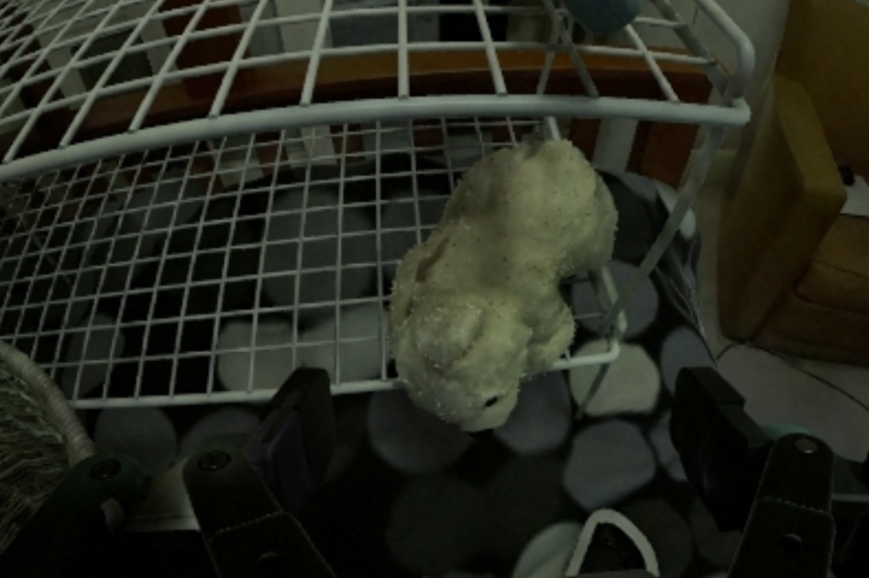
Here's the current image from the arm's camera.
measured depth of the white wire shelf rack near (337, 293) (inches):
13
the white hanger near (579, 548) distance (gripper tips) (inches):
12
forward reach from the gripper tips to the plush toy near (555, 203) (inches):
6
Euclidean distance to the surface at (278, 330) from fingertips (inches):
16
the surface at (647, 304) side relative to gripper (left/right):
right
the white wire shelf rack near (337, 293) sideways correction (inches):
4 to the left
Up or down in image to aim the fingers at the plush toy near (555, 203):
up
fingertips to the surface at (647, 304) along approach axis (inches):
15
